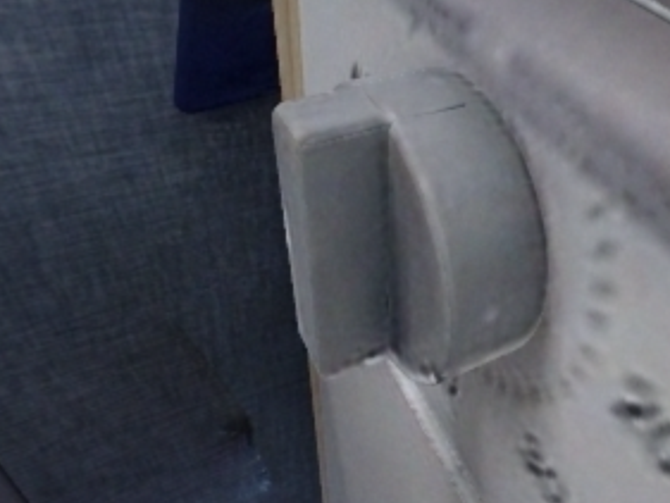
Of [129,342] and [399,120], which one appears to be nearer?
[399,120]

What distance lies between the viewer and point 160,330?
0.34 meters

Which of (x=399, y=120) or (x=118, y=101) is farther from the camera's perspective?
(x=118, y=101)

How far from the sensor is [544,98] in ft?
0.18

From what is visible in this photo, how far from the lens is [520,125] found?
0.06 meters

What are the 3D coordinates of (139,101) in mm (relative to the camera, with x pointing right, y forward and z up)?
(-71, 248, 61)

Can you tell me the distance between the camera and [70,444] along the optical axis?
0.37 metres

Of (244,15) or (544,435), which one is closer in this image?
(544,435)

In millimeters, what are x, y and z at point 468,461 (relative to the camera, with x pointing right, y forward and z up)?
(26, 108, -37)

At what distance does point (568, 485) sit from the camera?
7.5cm

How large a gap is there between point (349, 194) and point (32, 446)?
1.125 feet

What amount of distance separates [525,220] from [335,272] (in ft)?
0.08

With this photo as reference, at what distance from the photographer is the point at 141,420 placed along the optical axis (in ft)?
1.24

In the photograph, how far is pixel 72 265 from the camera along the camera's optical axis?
29.1cm

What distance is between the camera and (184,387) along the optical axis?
0.37 meters

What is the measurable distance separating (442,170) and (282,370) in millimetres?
350

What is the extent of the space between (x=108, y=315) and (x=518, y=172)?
286 millimetres

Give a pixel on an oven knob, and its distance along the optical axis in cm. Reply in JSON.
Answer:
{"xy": [413, 268], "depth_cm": 6.6}
